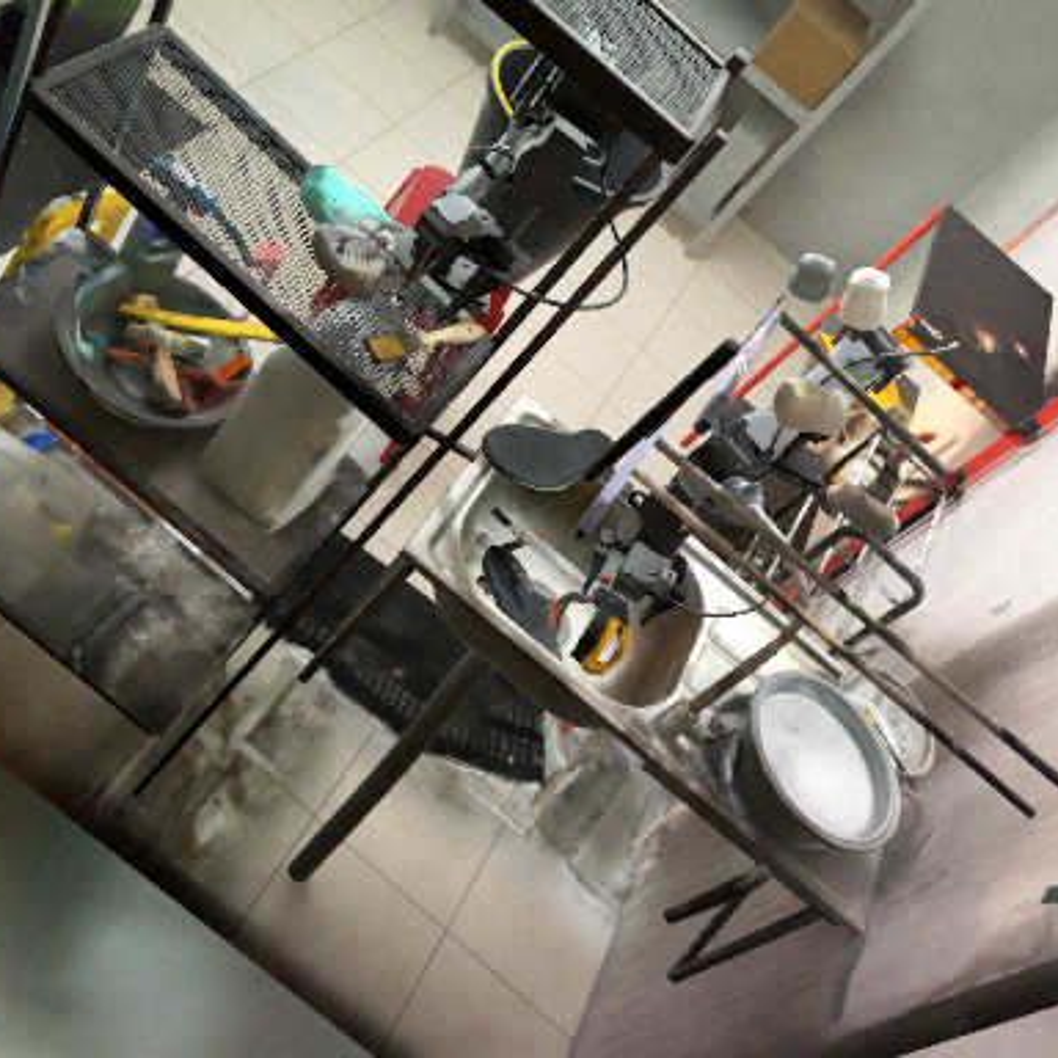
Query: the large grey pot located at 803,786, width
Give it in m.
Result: Approx. 0.23 m
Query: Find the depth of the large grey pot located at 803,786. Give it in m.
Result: Approx. 1.53 m
